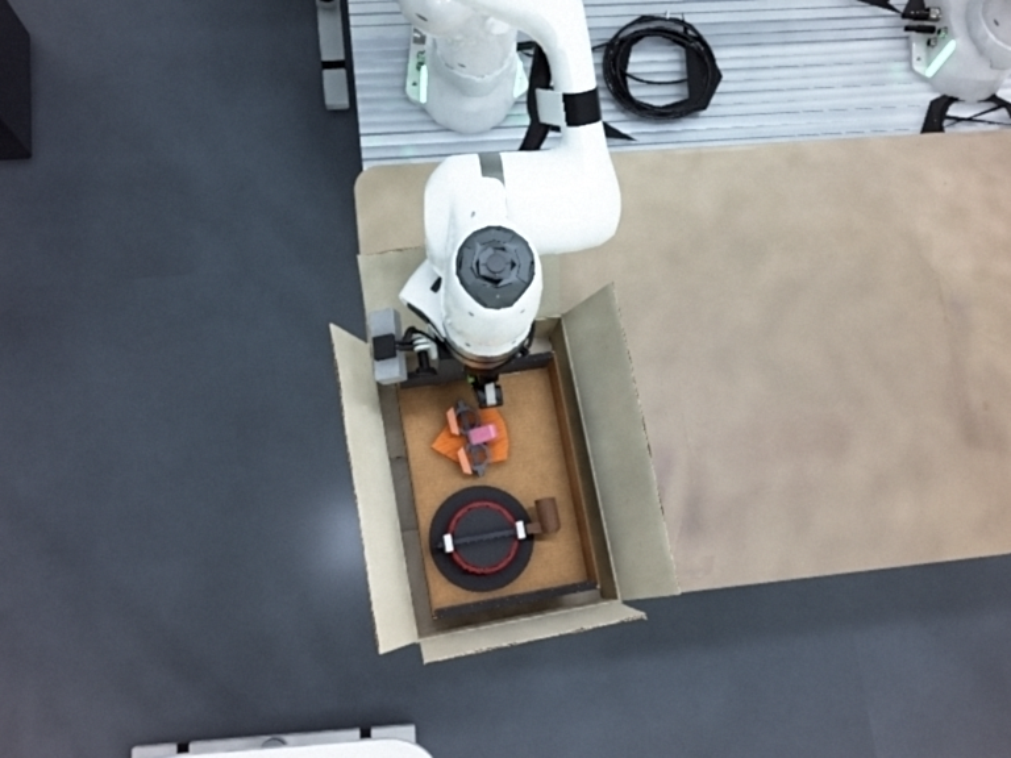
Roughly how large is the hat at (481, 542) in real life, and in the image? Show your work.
Actual span: about 12.2 cm
Opposite edges: (481, 485), (481, 591)
Apparent span = 591 - 485 = 106 px
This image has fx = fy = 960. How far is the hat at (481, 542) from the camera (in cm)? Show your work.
Distance = focal length * actual span / apparent span = 960 * 12.2 / 106 = 110.5 cm
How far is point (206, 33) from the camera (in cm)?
228.8
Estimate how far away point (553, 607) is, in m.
1.186
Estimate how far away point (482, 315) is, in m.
0.814
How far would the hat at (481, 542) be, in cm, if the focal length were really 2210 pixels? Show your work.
Distance = focal length * actual span / apparent span = 2210 * 12.2 / 106 = 254.4 cm
